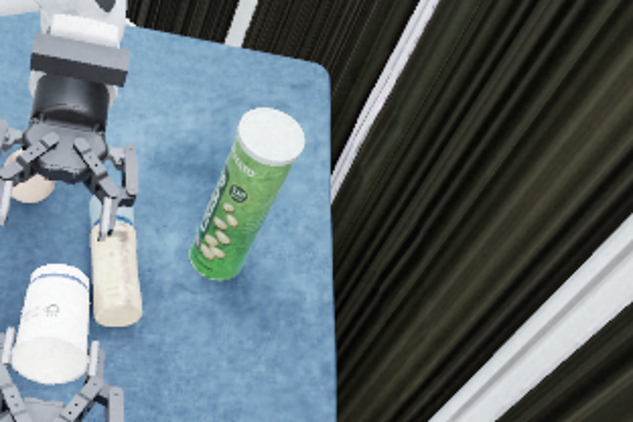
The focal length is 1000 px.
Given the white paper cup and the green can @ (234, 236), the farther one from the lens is the green can.
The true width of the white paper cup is 6 cm.
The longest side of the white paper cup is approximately 10 cm.
